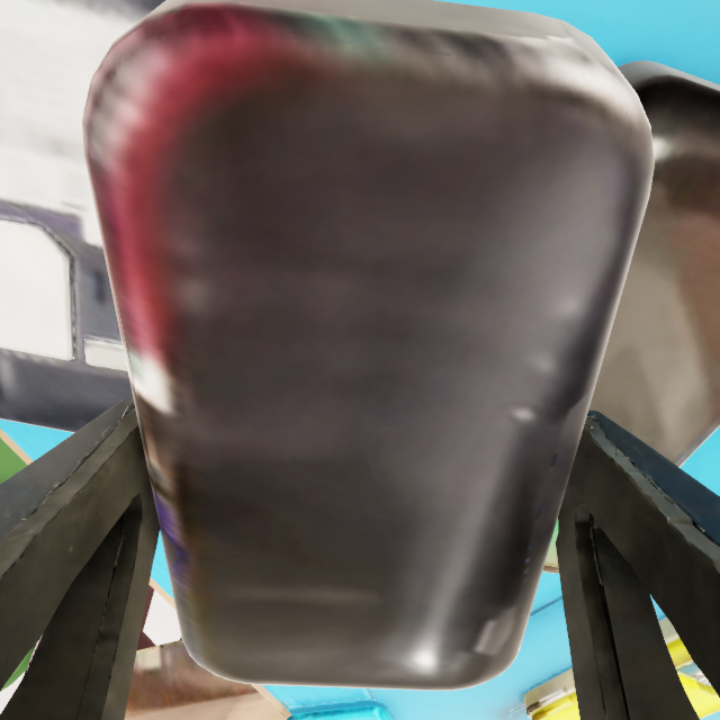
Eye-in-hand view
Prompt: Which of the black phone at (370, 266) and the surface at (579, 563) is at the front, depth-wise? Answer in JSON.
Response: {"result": "black phone at (370, 266)"}

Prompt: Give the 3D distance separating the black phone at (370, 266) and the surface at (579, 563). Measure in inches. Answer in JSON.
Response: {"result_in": 2.1}

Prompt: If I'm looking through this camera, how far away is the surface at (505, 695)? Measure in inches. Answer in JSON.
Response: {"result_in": 11.1}

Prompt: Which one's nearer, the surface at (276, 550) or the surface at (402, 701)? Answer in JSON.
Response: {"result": "surface at (276, 550)"}

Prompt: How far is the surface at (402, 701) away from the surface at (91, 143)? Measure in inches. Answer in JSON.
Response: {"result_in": 11.2}

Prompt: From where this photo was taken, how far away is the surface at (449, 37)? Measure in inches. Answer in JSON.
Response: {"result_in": 2.3}

